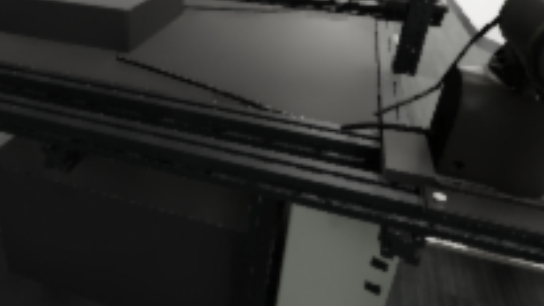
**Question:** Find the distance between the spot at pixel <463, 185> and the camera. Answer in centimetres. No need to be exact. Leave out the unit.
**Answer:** 37

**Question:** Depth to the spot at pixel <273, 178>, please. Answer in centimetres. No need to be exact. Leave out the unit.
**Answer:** 39

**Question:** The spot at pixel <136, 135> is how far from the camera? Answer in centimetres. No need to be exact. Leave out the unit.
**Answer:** 40

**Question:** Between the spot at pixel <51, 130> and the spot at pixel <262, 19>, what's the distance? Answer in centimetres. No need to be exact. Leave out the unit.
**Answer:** 50

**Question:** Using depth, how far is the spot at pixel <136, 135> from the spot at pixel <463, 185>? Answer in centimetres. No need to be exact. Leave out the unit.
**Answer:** 28

